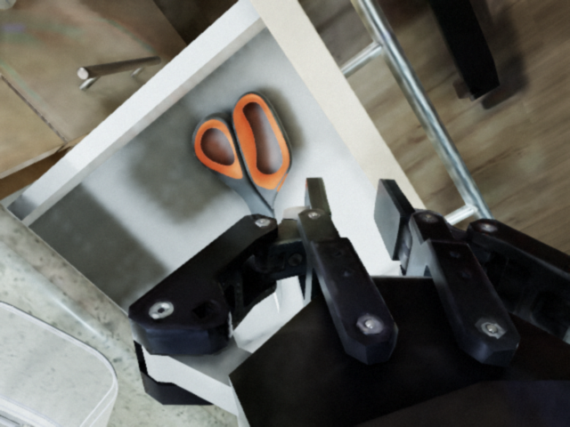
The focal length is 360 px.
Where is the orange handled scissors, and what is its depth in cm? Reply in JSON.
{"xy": [251, 187], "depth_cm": 29.4}
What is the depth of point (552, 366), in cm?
7.5
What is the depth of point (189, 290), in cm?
9.0
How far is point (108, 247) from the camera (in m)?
0.342
